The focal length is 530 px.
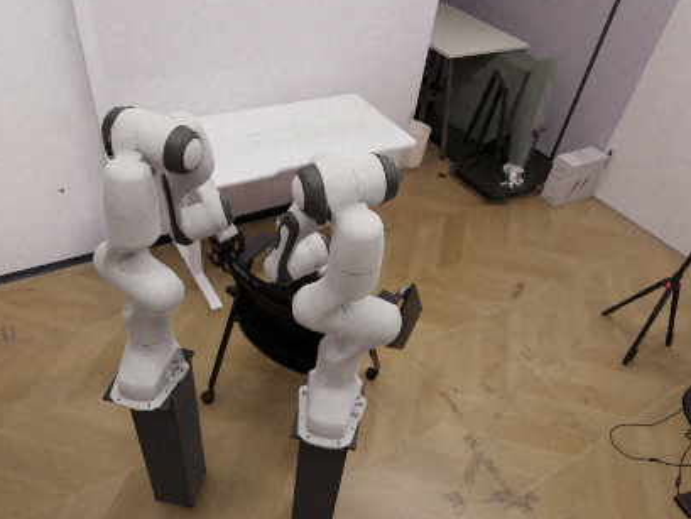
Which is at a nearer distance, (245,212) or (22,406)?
(22,406)

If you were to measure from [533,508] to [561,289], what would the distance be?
138.6 cm

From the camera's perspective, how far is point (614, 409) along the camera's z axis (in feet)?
8.022

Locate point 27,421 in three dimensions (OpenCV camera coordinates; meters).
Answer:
(-1.259, 0.643, 2.072)

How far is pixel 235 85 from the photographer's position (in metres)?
2.634

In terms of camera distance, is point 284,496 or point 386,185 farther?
point 284,496

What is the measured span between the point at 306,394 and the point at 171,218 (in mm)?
592

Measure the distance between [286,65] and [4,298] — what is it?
1791 mm

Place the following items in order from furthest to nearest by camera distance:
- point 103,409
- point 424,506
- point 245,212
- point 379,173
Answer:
point 245,212, point 103,409, point 424,506, point 379,173

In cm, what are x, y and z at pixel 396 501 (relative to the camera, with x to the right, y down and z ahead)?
(19.3, 92.3, 199.7)

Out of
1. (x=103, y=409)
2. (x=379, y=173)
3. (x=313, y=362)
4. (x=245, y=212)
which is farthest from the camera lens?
(x=245, y=212)

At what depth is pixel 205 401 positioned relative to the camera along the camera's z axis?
2.192m

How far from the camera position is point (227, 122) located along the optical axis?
2.580 m

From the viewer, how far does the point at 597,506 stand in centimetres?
207.5

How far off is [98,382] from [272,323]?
94.0 centimetres

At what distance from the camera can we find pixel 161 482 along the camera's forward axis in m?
1.793

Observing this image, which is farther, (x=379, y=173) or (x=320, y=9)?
(x=320, y=9)

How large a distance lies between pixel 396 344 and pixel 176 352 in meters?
0.871

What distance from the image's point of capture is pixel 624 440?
2.324 meters

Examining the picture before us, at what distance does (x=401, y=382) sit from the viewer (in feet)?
7.953

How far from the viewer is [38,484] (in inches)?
74.52

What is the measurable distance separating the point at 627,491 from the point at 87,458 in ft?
7.040

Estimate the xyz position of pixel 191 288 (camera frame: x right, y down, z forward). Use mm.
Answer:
(-795, 149, 2731)
